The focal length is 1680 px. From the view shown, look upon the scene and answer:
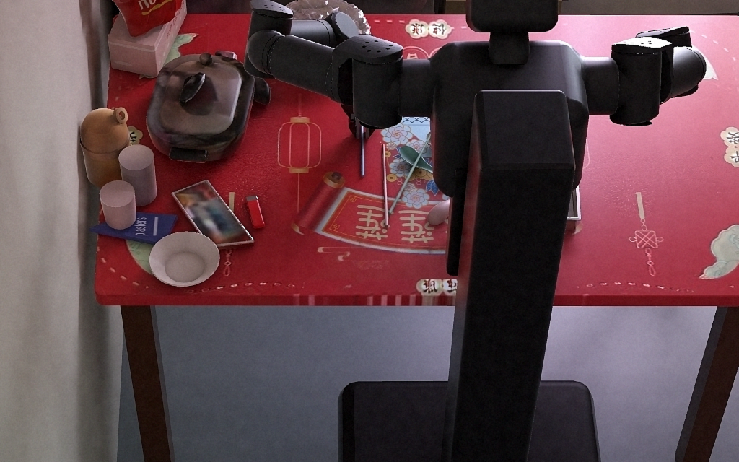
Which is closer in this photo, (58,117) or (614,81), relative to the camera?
(614,81)

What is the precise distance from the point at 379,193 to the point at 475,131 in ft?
2.596

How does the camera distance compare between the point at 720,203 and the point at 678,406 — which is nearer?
the point at 720,203

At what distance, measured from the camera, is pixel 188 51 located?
3.726 m

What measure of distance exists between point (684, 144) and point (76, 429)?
1.398 metres

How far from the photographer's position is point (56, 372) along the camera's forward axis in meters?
2.952

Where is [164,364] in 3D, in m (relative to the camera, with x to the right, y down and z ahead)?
(-0.497, 0.325, 4.084)

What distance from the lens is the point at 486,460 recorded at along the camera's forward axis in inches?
127.21

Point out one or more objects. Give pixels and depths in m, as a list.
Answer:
- small white dish [199, 251]: 3.346 m
- blue package [152, 222]: 3.386 m
- lidded pot [224, 141]: 3.466 m

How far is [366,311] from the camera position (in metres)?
4.201

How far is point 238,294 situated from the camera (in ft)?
10.785

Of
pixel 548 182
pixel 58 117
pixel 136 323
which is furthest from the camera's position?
pixel 136 323

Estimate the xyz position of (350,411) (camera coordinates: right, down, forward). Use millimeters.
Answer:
(-43, 402, 3737)

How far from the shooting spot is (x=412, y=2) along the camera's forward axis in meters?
4.418

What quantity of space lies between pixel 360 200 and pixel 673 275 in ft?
2.135

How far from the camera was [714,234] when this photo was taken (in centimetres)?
340.8

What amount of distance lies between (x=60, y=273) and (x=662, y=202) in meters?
1.244

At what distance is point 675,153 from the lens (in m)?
3.551
